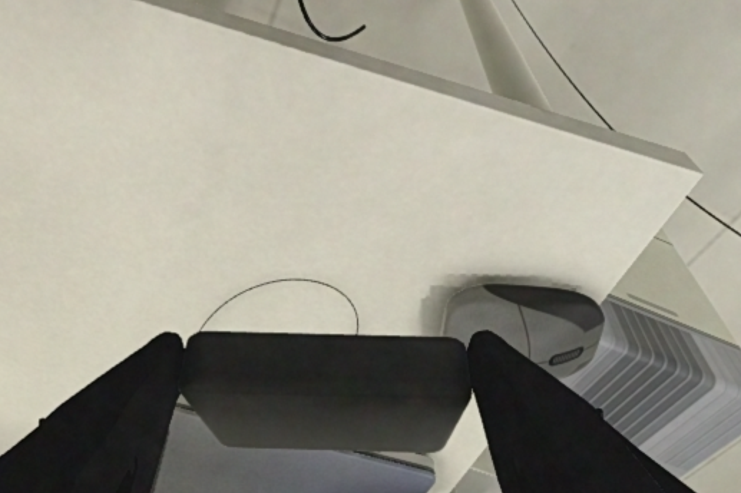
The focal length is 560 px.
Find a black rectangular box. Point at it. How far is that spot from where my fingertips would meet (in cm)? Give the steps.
Where the fingertips would meet: at (326, 376), depth ≈ 11.2 cm
Black rectangular box: at (343, 403), depth ≈ 10.7 cm
Forward = object depth − fingertip depth = 10.7 − 11.2 = -0.5 cm
Right of the fingertips ≈ 0.3 cm
Down from the fingertips ≈ 0.3 cm
Total distance = √(forward² + right² + down²) = √((-0.5)² + 0.3² + 0.3²) = 0.7 cm
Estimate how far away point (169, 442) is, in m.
0.447
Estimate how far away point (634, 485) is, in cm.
7.3
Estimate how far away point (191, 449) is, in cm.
44.9
